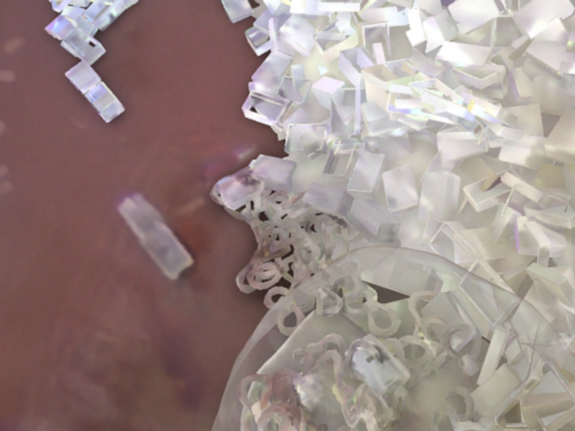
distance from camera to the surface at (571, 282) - 312mm
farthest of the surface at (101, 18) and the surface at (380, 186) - The surface at (101, 18)
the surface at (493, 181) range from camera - 356mm
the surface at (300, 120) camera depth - 455mm
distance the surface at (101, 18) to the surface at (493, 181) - 340mm
